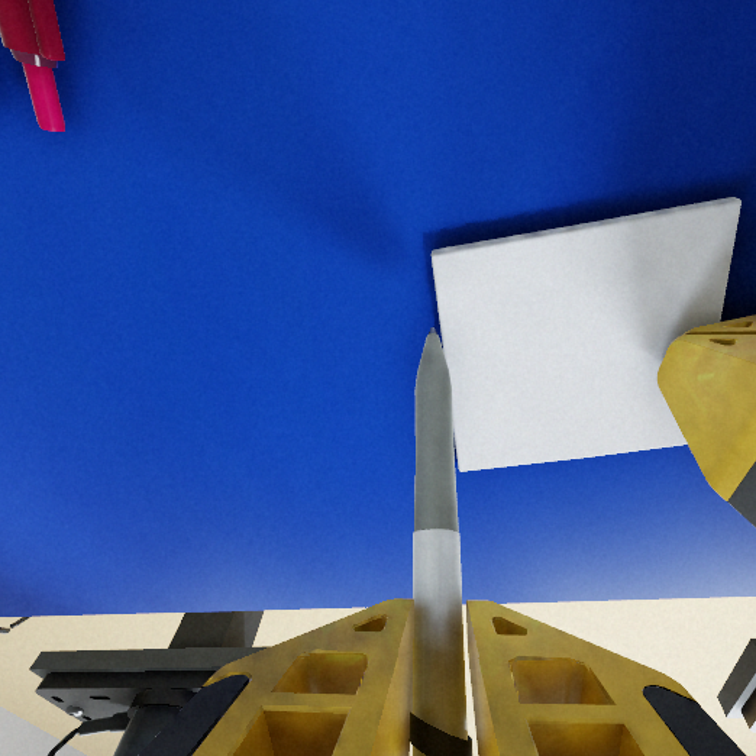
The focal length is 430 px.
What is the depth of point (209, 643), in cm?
31.2
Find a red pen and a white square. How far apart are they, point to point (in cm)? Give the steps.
Red pen: pixel (26, 5), depth ~ 8.5 cm
White square: pixel (564, 361), depth ~ 13.1 cm
Offset across the image ~ 13.9 cm
Depth offset = 13.1 - 8.5 = 4.6 cm
Straight-line distance = sqrt(offset across the image**2 + depth offset**2) = sqrt(13.9**2 + 4.6**2) = 14.6 cm
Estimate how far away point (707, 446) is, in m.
0.106
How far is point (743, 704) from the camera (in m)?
0.266
